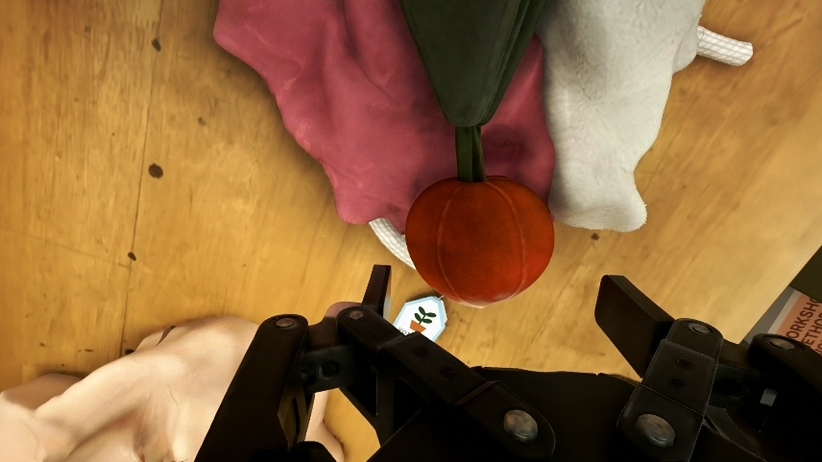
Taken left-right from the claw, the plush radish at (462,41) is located 13 mm to the left.
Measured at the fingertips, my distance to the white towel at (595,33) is 112 mm.
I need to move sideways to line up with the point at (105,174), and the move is 242 mm to the left.
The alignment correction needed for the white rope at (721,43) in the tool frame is 134 mm to the right and 101 mm up.
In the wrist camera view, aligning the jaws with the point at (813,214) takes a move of 233 mm to the right and 0 mm up.
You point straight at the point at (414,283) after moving 35 mm to the left and 54 mm down.
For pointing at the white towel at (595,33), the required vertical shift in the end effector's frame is up.
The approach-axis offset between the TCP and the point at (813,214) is 101 mm.
